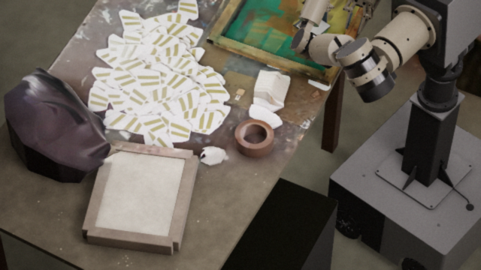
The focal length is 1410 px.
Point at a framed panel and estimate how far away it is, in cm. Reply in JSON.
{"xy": [124, 195], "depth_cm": 419.9}
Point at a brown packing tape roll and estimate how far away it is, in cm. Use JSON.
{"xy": [267, 147], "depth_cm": 432.4}
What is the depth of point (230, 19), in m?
4.679
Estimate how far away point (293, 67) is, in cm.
454.1
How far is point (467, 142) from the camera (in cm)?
507.9
